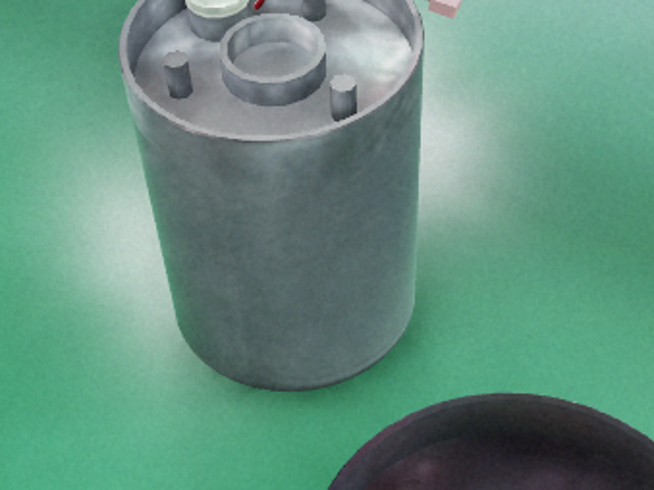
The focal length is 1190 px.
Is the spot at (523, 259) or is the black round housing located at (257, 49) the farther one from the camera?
the spot at (523, 259)
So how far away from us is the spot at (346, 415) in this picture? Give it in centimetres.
approx. 27.0cm
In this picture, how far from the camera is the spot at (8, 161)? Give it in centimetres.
approx. 32.8cm
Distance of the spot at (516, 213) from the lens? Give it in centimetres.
approx. 30.9cm
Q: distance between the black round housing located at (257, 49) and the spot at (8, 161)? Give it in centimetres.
approx. 11.2cm
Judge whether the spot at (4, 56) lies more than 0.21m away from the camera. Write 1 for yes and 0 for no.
1
